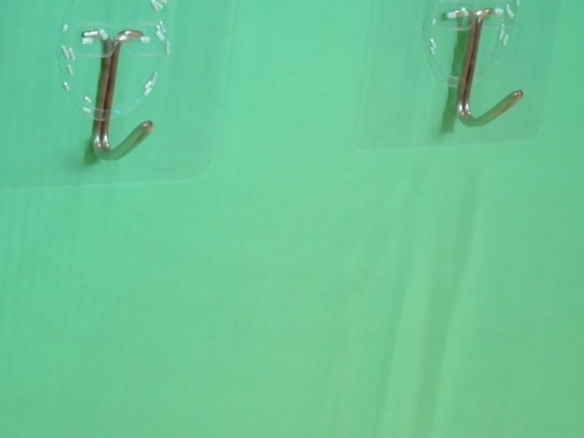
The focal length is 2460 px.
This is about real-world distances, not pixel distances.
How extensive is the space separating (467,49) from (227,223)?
0.068 meters

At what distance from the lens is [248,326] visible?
0.532m

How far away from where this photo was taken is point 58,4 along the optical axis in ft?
1.569

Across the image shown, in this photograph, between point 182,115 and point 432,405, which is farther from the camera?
point 432,405

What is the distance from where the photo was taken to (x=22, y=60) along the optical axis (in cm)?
47.7

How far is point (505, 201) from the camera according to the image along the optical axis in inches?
22.37

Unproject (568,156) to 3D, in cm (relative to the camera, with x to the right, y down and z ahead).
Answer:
(6.4, -1.4, 57.7)

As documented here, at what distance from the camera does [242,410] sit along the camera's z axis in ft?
1.767

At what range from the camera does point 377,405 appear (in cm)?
56.3

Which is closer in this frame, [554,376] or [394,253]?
[394,253]

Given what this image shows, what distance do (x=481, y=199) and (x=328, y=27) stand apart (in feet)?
0.218

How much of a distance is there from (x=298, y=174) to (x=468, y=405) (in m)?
0.085

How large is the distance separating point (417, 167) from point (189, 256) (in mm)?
62

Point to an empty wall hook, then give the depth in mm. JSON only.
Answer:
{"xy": [104, 45], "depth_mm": 480}

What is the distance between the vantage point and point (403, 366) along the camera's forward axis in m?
0.564

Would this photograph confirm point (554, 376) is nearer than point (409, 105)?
No

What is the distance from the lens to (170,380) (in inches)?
20.62

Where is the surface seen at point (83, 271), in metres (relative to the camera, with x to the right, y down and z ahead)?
(-0.043, 0.011, 0.501)
